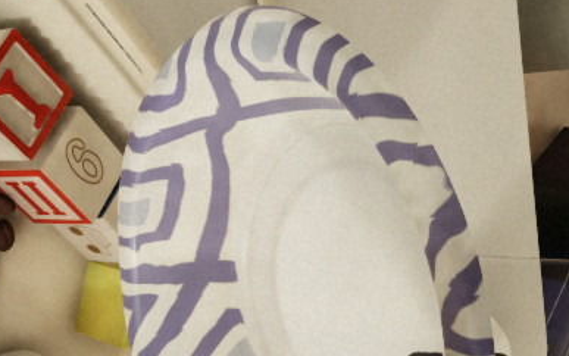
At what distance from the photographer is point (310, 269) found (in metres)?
0.233

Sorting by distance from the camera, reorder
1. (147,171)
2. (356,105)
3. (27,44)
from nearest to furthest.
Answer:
(356,105)
(147,171)
(27,44)

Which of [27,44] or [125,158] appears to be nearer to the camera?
[125,158]

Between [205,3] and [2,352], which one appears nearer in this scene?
[2,352]

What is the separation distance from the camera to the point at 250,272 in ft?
0.838

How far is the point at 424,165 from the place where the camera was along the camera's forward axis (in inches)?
5.69

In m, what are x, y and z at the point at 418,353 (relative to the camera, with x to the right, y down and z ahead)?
(0.027, 0.035, 0.155)

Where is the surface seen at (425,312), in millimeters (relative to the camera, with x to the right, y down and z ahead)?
(35, 34, 196)

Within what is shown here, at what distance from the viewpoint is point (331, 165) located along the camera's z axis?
0.221 m

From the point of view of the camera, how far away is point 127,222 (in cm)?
24.6

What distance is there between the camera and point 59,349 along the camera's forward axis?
0.321m

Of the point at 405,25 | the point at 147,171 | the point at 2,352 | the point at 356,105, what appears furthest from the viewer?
the point at 405,25

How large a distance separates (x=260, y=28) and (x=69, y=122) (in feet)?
0.394

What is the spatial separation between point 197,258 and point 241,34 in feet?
0.294

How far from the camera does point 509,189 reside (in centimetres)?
66.7

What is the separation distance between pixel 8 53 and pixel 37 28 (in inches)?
0.65

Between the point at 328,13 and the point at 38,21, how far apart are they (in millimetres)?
201

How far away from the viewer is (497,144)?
24.99 inches

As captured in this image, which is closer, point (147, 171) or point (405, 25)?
point (147, 171)

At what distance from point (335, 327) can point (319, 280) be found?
1.4 cm

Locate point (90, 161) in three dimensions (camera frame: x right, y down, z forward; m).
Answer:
(-0.067, -0.006, 0.286)

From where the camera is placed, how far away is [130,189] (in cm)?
24.2

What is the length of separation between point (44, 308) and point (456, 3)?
14.08 inches
